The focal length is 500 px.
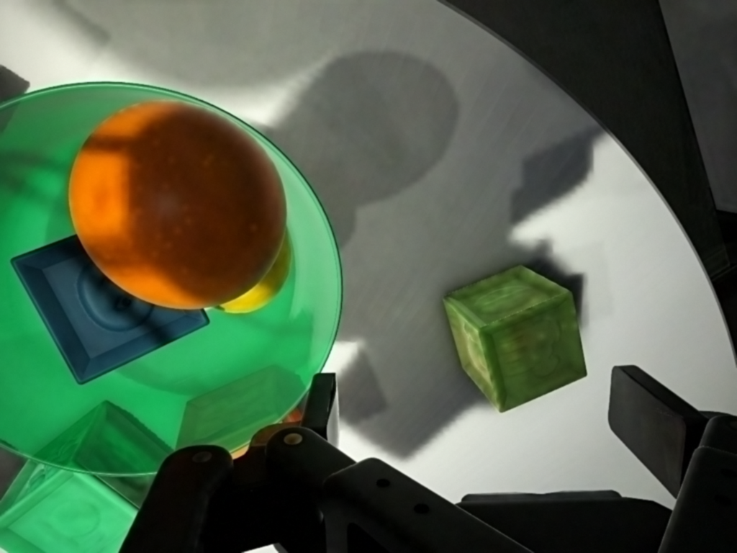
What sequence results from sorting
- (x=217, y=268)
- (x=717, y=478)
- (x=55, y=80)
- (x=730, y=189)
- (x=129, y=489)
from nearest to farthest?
(x=717, y=478), (x=217, y=268), (x=55, y=80), (x=129, y=489), (x=730, y=189)

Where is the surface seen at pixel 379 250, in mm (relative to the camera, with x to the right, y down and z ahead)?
(6, -15, 286)

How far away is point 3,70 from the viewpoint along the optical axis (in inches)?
8.78

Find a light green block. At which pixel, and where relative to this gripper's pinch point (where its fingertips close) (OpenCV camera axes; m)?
[510,343], offset (0.042, 0.001, 0.094)

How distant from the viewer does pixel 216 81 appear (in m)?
0.243

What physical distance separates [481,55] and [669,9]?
102.1 centimetres

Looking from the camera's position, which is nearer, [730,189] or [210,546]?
[210,546]

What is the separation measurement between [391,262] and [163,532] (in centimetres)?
21.9

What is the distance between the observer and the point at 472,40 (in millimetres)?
263

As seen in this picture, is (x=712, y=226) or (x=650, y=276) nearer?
(x=650, y=276)

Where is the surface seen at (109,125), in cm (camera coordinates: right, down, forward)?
(-7.7, -4.5, 14.8)

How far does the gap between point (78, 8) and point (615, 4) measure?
1.106 meters

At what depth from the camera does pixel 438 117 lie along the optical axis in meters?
0.271

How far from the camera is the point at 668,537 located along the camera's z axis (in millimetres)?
74

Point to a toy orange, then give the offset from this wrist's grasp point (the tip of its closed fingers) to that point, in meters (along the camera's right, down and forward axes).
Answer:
(189, 230), offset (-0.084, -0.048, -0.026)

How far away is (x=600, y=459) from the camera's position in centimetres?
37.2

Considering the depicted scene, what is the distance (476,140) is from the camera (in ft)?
0.918

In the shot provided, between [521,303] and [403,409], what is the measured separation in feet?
0.349

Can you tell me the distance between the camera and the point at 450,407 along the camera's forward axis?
0.329 metres
